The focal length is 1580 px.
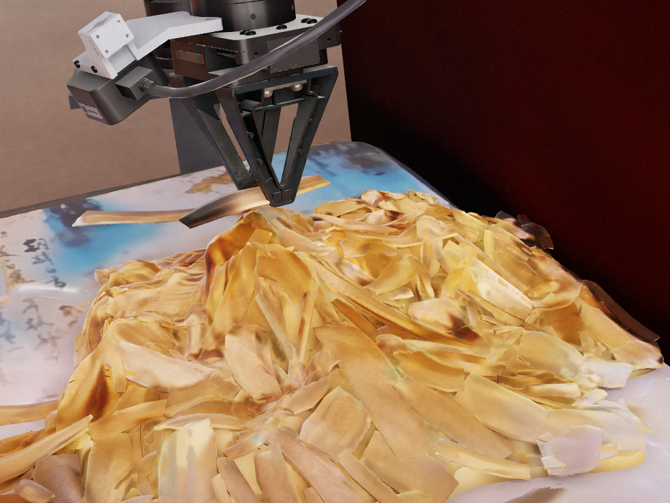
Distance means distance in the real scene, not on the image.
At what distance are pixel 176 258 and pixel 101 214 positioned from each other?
13.1 cm

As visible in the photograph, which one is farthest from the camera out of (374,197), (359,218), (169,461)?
(374,197)

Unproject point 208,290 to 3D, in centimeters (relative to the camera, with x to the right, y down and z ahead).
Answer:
(-7.3, 2.3, 90.7)

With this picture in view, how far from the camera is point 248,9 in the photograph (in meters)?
0.84

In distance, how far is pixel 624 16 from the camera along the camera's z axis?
0.94 m

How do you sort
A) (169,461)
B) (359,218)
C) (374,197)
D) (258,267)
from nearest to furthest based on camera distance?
(169,461), (258,267), (359,218), (374,197)

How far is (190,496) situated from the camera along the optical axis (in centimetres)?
73.8

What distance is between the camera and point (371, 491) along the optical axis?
74.4 cm

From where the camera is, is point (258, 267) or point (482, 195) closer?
point (258, 267)

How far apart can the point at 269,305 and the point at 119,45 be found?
161 millimetres

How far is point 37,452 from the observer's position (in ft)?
2.59

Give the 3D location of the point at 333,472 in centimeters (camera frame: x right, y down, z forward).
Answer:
(-0.1, 10.5, 74.9)

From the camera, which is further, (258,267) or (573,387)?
(258,267)

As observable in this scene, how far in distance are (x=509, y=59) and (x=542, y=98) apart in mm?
38

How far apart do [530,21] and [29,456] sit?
44.1cm

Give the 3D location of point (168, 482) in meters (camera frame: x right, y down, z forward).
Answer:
(-0.079, 0.109, 0.746)

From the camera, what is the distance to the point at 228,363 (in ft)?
2.71

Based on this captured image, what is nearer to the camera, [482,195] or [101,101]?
[101,101]

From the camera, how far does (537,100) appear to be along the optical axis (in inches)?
40.93

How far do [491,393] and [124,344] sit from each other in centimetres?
20.2

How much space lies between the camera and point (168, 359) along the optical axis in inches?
33.07

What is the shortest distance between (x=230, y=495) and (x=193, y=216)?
0.662ft

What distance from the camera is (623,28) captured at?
948mm
